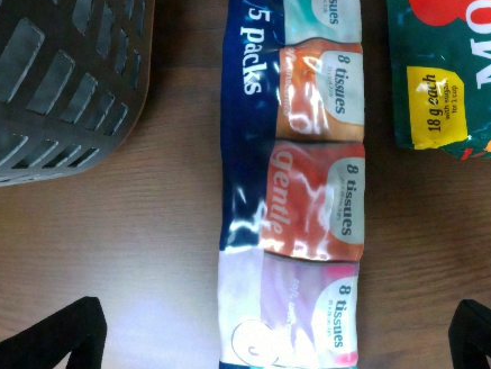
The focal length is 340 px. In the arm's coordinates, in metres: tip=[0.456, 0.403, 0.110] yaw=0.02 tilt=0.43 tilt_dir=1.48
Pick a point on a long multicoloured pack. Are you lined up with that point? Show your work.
Long multicoloured pack: pixel (274, 204)
Going straight down, the gripper lands at: (275, 282)
Offset right in the picture ≈ -0.001 m
Offset up in the picture ≈ 0.036 m
Picture right, in the arm's axes = (cos(yaw), sin(yaw)) = (cos(0.02), sin(0.02)) = (1.000, 0.020)
Picture up, in the arm's axes = (-sin(yaw), cos(yaw)) = (-0.020, 1.000)
Move = offset right * picture right + offset up * picture up = -0.001 * (1.000, 0.020) + 0.036 * (-0.020, 1.000) = (-0.002, 0.036) m
New position = tip + move = (0.456, 0.403) + (-0.002, 0.036) = (0.454, 0.439) m
Length of the move = sqrt((-0.002)^2 + 0.036^2) = 0.036 m
Lined up (within 0.02 m)? 0.036 >= 0.02, so no
